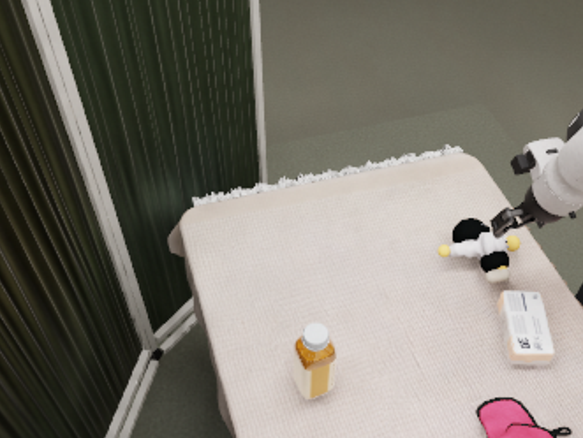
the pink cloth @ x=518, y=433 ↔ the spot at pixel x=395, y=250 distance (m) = 0.5
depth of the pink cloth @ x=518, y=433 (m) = 1.0
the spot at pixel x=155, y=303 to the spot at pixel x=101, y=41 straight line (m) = 0.8
